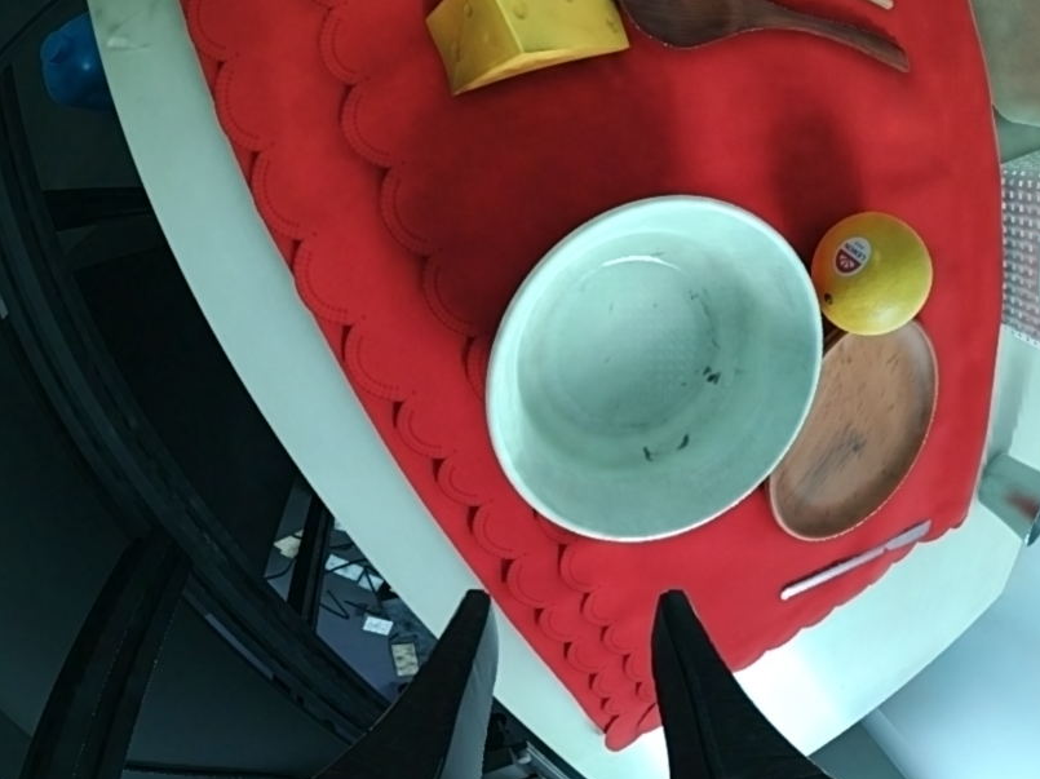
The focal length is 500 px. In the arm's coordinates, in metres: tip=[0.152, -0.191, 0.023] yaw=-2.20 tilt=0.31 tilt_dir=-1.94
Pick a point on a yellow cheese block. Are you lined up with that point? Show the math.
Yellow cheese block: at (488, 10)
Spot straight below the gripper: (527, 500)
Offset right in the picture: about -0.007 m
Offset up in the picture: about 0.156 m
Picture right, in the arm's axes = (cos(yaw), sin(yaw)) = (cos(-2.20), sin(-2.20)) = (-0.589, -0.808)
Picture up, in the arm's axes = (-sin(yaw), cos(yaw)) = (0.808, -0.589)
Move = offset right * picture right + offset up * picture up = -0.007 * (-0.589, -0.808) + 0.156 * (0.808, -0.589) = (0.130, -0.086) m
Goal = tip + move = (0.152, -0.191) + (0.130, -0.086) = (0.282, -0.277) m
Length of the move = sqrt(0.130^2 + (-0.086)^2) = 0.156 m
Lined up (within 0.02 m)? 0.156 >= 0.02, so no
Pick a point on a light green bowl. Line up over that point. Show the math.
Light green bowl: at (603, 345)
Spot straight below the gripper: (527, 500)
Offset right in the picture: about 0.042 m
Offset up in the picture: about 0.039 m
Picture right, in the arm's axes = (cos(yaw), sin(yaw)) = (cos(-2.20), sin(-2.20)) = (-0.589, -0.808)
Picture up, in the arm's axes = (-sin(yaw), cos(yaw)) = (0.808, -0.589)
Move = offset right * picture right + offset up * picture up = 0.042 * (-0.589, -0.808) + 0.039 * (0.808, -0.589) = (0.007, -0.057) m
Goal = tip + move = (0.152, -0.191) + (0.007, -0.057) = (0.159, -0.248) m
Length of the move = sqrt(0.007^2 + (-0.057)^2) = 0.057 m
Lined up before moving (within 0.02 m)? 0.057 >= 0.02, so no
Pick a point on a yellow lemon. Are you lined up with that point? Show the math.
Yellow lemon: at (888, 260)
Spot straight below the gripper: (527, 500)
Offset right in the picture: about 0.154 m
Offset up in the picture: about 0.084 m
Picture right, in the arm's axes = (cos(yaw), sin(yaw)) = (cos(-2.20), sin(-2.20)) = (-0.589, -0.808)
Picture up, in the arm's axes = (-sin(yaw), cos(yaw)) = (0.808, -0.589)
Move = offset right * picture right + offset up * picture up = 0.154 * (-0.589, -0.808) + 0.084 * (0.808, -0.589) = (-0.023, -0.174) m
Goal = tip + move = (0.152, -0.191) + (-0.023, -0.174) = (0.129, -0.365) m
Length of the move = sqrt((-0.023)^2 + (-0.174)^2) = 0.176 m
Lined up (within 0.02 m)? 0.176 >= 0.02, so no
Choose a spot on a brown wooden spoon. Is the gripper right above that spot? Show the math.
Brown wooden spoon: at (669, 4)
Spot straight below the gripper: (527, 500)
Offset right in the picture: about 0.070 m
Offset up in the picture: about 0.184 m
Picture right, in the arm's axes = (cos(yaw), sin(yaw)) = (cos(-2.20), sin(-2.20)) = (-0.589, -0.808)
Picture up, in the arm's axes = (-sin(yaw), cos(yaw)) = (0.808, -0.589)
Move = offset right * picture right + offset up * picture up = 0.070 * (-0.589, -0.808) + 0.184 * (0.808, -0.589) = (0.107, -0.165) m
Goal = tip + move = (0.152, -0.191) + (0.107, -0.165) = (0.259, -0.356) m
Length of the move = sqrt(0.107^2 + (-0.165)^2) = 0.197 m
Lined up (within 0.02 m)? 0.197 >= 0.02, so no
